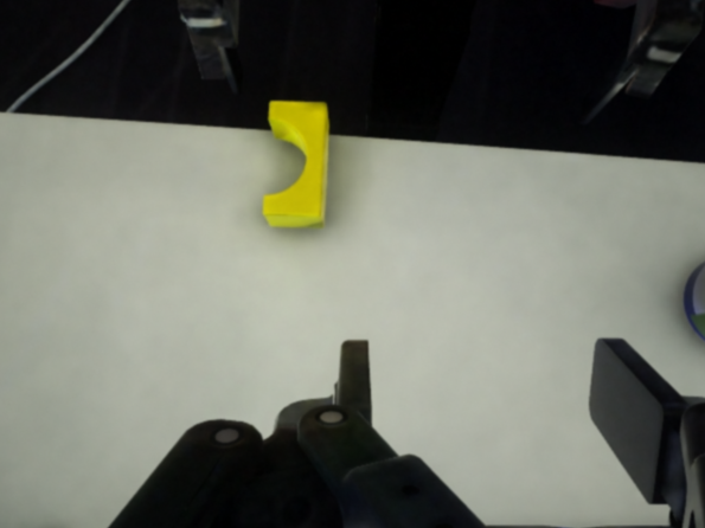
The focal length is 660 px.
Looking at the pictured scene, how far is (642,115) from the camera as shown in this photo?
1.149m

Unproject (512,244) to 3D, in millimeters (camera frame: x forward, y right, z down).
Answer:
(359, 87, -11)

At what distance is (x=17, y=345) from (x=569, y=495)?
0.300 metres

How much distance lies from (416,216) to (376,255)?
0.101 feet

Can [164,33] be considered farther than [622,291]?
Yes

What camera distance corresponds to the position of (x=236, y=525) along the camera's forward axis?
11.3 cm

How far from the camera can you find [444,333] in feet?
1.157

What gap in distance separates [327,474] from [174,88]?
1.152 meters

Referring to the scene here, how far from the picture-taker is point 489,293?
1.166 ft

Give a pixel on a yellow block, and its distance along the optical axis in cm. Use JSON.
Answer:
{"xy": [277, 208], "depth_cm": 33.1}

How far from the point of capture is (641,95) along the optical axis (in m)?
0.305

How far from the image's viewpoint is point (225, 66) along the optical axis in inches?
13.93

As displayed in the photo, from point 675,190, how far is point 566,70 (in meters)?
0.876

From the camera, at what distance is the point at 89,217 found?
36.2 cm

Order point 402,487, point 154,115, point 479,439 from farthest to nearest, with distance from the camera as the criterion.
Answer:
point 154,115 > point 479,439 > point 402,487

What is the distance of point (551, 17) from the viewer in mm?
1175

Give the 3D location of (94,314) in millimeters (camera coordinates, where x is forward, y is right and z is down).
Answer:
(355, -139, 27)

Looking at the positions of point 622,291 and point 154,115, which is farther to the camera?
point 154,115
